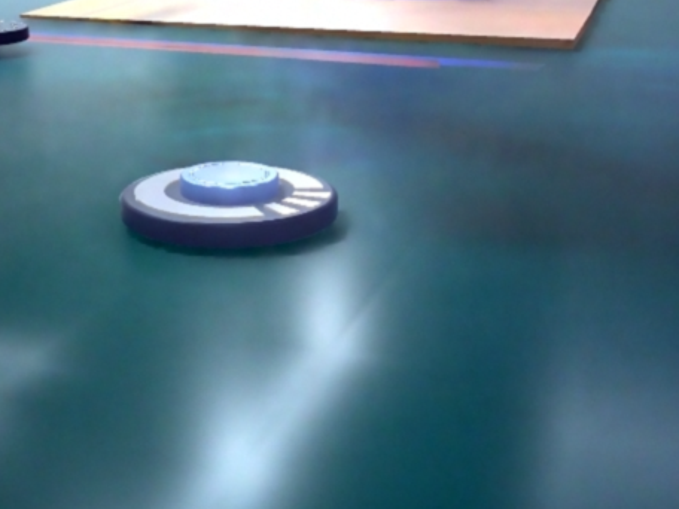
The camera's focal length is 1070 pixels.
Guess how far the surface at (353, 21) is from the lens. Measure in inches. Number only. -> 18.4
Give me the range from the camera to the tan board at (536, 17). Measure in inches. Number only. -> 19.0
Depth check: which is nearer the camera, the surface at (240, 218) or the surface at (428, 5)? -> surface at (240, 218)
Estimate the true distance between the surface at (428, 5) and the tan board at (536, 17). Measure in inches. Number only. -> 2.4
How far back from the lens is the surface at (373, 17)? Measure in inches. Number only. -> 19.0
Is the surface at (298, 191) at less than 20 inches from the camera? -> Yep.
